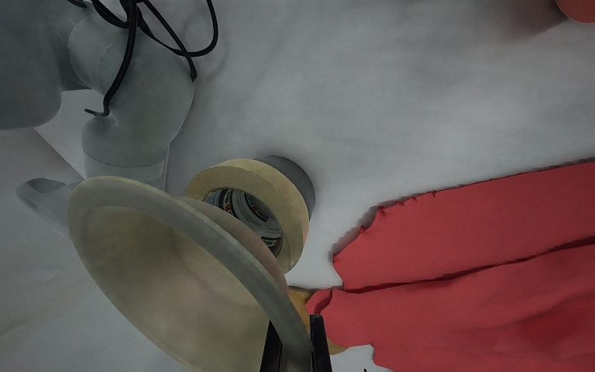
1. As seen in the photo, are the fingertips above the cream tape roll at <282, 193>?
No.
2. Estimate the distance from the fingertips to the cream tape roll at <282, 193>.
I estimate 79 millimeters.
